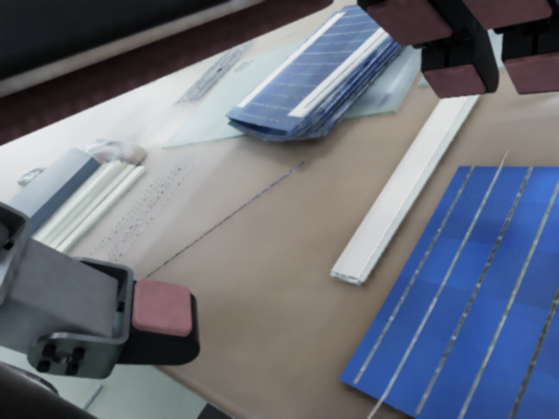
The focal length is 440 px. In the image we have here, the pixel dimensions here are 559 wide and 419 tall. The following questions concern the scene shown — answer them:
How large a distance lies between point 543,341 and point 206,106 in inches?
23.64

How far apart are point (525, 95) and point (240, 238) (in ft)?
0.783

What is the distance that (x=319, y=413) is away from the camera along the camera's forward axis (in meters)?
0.222

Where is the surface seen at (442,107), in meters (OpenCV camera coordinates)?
(0.124, -0.078, 0.336)

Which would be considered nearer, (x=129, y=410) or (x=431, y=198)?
(x=431, y=198)

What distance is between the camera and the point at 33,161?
128.3cm

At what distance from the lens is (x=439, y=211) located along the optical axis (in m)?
0.268

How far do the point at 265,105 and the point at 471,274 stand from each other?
0.991ft

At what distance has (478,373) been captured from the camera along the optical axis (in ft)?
0.625

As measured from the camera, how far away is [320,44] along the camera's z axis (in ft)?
1.652

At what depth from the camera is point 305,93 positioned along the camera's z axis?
1.409 feet

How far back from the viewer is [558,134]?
262 millimetres

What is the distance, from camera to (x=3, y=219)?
144 mm

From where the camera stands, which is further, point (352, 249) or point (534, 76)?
point (352, 249)

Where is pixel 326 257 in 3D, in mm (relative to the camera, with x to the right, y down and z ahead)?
(32, 33, 299)

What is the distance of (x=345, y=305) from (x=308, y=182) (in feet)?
0.472

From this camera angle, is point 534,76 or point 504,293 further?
point 504,293
